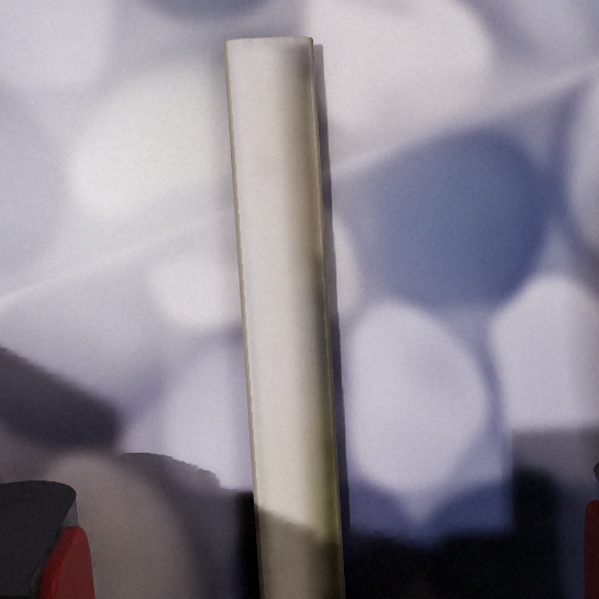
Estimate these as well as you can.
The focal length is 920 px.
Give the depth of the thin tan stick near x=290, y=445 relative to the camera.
8.1 in
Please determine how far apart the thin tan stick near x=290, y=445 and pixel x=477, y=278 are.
2.3 in
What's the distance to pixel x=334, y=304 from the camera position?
8.4 in
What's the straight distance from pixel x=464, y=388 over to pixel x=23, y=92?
4.8 in
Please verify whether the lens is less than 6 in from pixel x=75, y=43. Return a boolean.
false
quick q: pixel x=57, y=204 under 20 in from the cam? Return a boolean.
true
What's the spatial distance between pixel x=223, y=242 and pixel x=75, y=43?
2.2 in
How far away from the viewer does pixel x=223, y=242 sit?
8.4 in
